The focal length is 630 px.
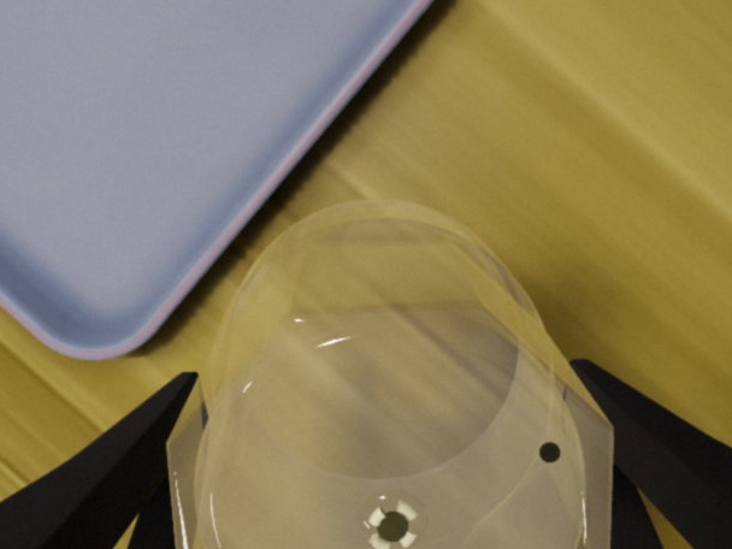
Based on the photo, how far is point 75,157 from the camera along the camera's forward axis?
23.7cm

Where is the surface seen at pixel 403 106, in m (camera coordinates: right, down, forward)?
(0.014, -0.060, 0.227)

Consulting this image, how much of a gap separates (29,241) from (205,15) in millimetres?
109

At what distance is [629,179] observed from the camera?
22.1 cm

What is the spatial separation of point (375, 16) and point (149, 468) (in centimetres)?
18.1

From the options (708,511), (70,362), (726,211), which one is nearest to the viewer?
(708,511)

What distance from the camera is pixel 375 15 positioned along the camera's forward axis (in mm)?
221

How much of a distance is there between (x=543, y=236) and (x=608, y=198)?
2.6 cm

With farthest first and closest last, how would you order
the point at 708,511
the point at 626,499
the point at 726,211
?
the point at 726,211 → the point at 626,499 → the point at 708,511

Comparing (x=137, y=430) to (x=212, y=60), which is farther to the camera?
(x=212, y=60)

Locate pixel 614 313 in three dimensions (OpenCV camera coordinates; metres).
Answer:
(0.089, 0.014, 0.226)

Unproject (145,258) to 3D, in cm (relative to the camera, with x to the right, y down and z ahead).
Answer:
(-8.4, -0.6, 23.8)

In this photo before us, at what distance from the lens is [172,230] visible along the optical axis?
0.236 metres

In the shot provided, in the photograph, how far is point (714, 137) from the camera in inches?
8.55

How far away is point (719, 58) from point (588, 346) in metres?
0.108

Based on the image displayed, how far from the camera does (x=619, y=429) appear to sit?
91 mm

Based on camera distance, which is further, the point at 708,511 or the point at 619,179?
the point at 619,179

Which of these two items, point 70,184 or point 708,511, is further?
point 70,184

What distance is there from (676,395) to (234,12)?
0.690 ft

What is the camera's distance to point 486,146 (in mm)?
225

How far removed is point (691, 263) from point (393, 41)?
12.9 cm

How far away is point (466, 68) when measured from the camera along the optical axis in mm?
223

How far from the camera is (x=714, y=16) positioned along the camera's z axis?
0.701 feet
